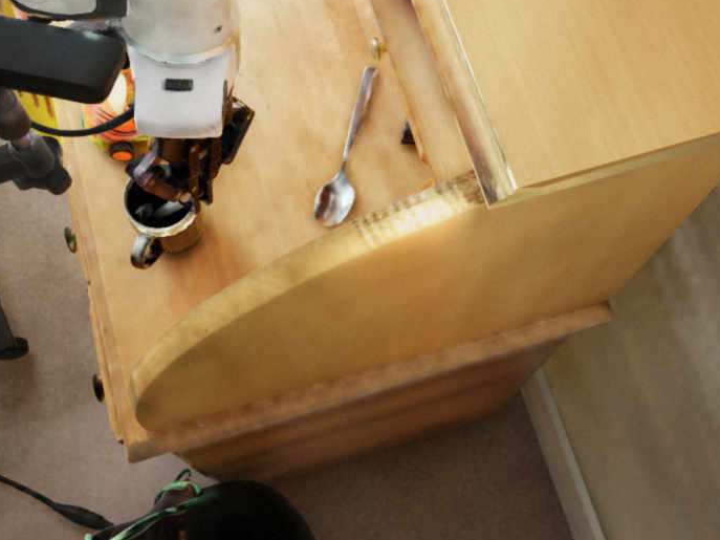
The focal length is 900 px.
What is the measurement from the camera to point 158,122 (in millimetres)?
647

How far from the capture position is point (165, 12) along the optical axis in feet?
2.03

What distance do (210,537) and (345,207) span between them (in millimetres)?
485

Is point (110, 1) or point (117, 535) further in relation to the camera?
point (117, 535)

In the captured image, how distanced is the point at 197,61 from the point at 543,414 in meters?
1.05

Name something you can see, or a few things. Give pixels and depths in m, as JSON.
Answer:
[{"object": "metal spoon", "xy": [330, 212], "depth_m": 0.963}]

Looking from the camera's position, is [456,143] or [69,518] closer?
[456,143]

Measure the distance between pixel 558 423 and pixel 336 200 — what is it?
0.70m

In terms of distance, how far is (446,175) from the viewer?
57.9 centimetres

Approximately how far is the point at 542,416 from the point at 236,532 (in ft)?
2.00

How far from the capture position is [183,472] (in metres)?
1.31

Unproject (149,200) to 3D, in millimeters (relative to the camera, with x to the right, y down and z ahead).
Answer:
(-221, -73, 940)

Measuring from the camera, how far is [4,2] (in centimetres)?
124.8

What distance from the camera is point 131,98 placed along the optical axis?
37.53 inches

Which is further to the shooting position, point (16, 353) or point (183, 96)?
point (16, 353)

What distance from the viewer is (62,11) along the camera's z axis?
0.61m

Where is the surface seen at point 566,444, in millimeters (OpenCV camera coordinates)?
(339, 285, 1475)

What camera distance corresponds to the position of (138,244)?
34.28 inches
